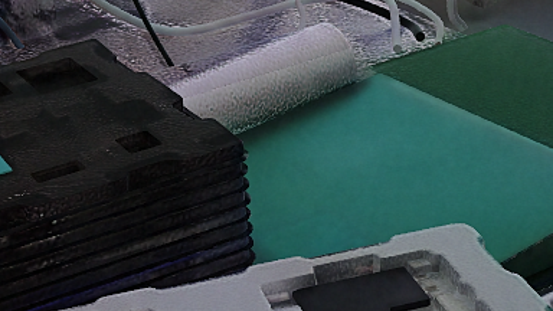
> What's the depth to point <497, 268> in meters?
0.630m
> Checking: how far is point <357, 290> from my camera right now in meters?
0.632m
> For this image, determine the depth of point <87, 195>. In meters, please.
0.675m
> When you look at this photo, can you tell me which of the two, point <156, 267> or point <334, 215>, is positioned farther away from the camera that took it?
Point <334, 215>
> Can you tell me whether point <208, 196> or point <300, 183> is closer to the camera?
Point <208, 196>
